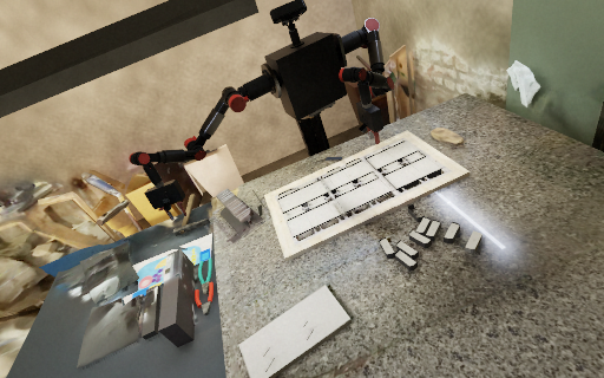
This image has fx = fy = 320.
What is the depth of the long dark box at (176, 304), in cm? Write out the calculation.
Actual span ≈ 33.3 cm
Opposite edges: (176, 250), (176, 346)
Apparent span = 346 - 250 = 96 px
Depth = focal length × actual span / apparent span = 320 × 33.3 / 96 = 111.0 cm
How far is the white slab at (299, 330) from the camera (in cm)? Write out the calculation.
Actual span ≈ 29.4 cm
Opposite edges: (246, 368), (338, 303)
Apparent span = √((338 - 246)² + (368 - 303)²) = 113 px
Depth = focal length × actual span / apparent span = 320 × 29.4 / 113 = 83.3 cm
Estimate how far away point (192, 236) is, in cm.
141.9
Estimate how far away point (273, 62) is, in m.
1.43
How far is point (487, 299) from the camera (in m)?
0.80
